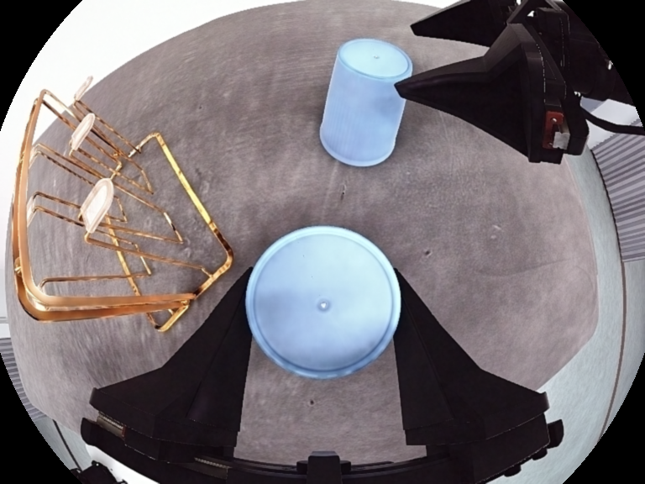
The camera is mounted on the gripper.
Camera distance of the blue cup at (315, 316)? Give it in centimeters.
7.8 cm
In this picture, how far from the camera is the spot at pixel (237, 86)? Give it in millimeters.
251 mm
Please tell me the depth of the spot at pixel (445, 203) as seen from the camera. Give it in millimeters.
224 mm
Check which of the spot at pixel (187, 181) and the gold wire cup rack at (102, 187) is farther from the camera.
the spot at pixel (187, 181)
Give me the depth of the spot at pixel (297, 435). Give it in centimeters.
18.5 cm
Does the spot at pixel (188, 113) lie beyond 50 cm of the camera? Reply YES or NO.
NO
